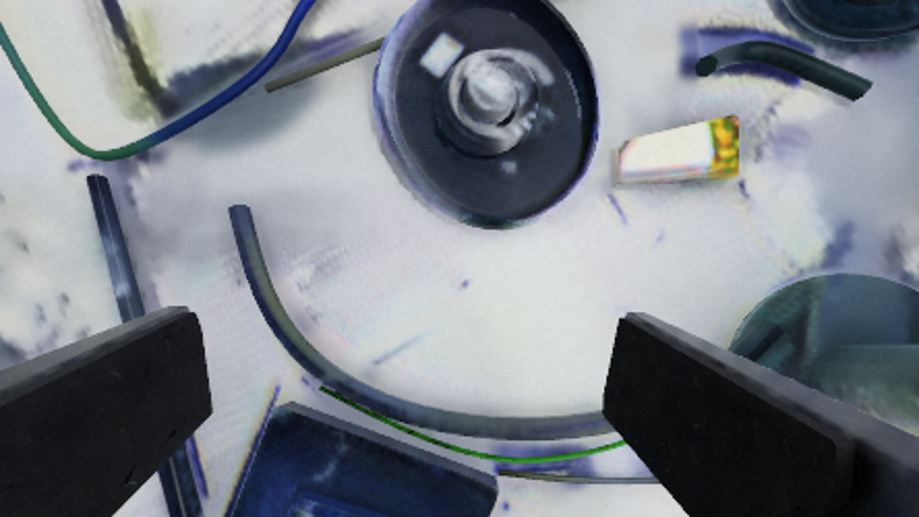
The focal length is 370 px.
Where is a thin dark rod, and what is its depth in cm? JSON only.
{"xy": [123, 269], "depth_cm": 14.7}
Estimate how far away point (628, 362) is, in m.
0.075
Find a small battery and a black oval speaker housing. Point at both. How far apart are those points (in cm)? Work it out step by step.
Small battery: pixel (702, 149), depth ≈ 13.1 cm
Black oval speaker housing: pixel (458, 118), depth ≈ 13.7 cm
Gap in the image plane ≈ 8.7 cm
Depth gap = 13.7 - 13.1 = 0.6 cm
Total distance = √(gap in the image plane² + depth gap²) = √(8.7² + 0.6²) = 8.7 cm
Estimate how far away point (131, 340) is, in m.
0.060
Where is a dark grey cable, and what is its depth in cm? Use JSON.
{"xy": [299, 342], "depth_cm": 13.9}
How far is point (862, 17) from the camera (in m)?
0.135
